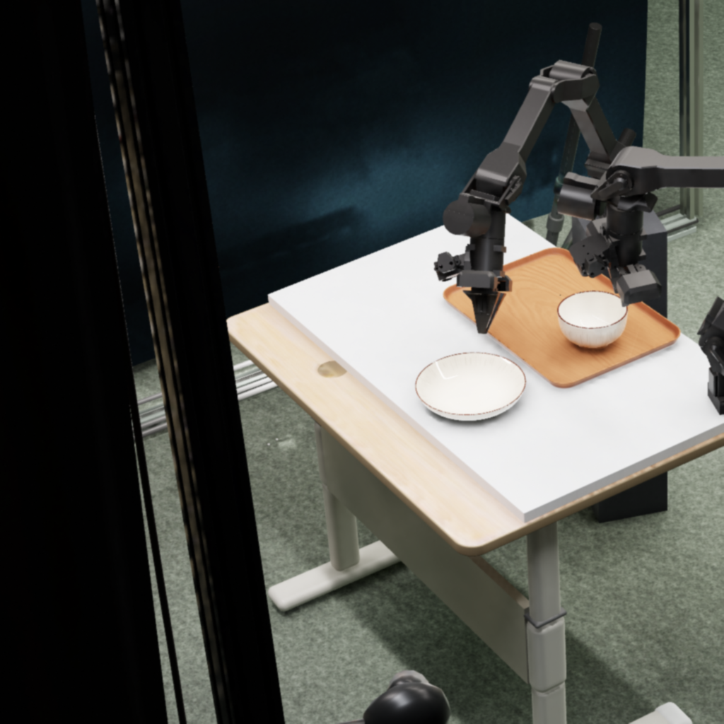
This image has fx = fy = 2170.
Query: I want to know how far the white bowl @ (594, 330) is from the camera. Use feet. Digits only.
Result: 11.7
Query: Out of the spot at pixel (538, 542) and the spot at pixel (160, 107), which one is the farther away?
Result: spot at pixel (538, 542)
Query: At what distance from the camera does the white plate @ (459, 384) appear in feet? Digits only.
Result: 11.7
